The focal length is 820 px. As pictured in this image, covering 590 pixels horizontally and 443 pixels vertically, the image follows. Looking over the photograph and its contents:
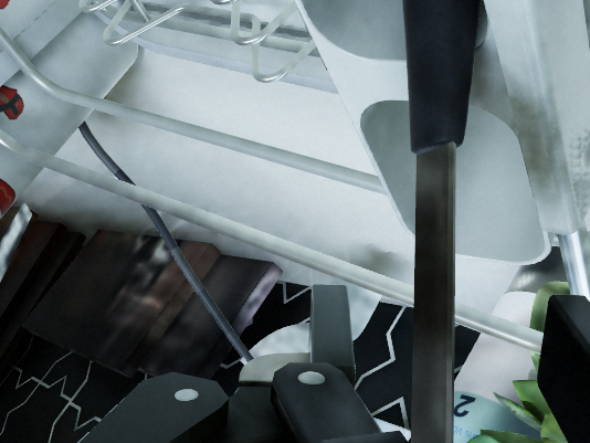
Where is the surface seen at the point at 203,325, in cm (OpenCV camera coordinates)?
(-9.2, 10.4, 82.6)

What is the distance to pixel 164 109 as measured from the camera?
0.67 meters

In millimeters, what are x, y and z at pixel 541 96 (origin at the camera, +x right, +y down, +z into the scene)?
(54, -27, 178)

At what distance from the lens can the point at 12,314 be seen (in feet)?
3.94

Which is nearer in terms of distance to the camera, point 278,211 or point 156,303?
point 278,211

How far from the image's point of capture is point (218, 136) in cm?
41.4

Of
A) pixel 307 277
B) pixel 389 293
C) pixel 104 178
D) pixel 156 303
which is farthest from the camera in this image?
pixel 156 303

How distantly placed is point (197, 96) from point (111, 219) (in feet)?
1.60

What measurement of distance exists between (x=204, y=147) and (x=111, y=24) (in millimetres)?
227

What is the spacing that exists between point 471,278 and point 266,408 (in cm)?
49.0

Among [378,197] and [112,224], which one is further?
[112,224]

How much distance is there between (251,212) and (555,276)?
0.34m

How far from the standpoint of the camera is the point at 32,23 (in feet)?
1.60

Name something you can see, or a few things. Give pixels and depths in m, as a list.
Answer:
- dish rack (20, 59): 0.485 m
- dark wooden block (135, 287): 0.937 m
- serving spoon (446, 50): 0.168 m

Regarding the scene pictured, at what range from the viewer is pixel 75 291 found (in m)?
1.04

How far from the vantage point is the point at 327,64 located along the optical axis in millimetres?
201

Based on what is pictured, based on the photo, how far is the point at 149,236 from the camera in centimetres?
100.8

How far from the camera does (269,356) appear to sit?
0.14 m
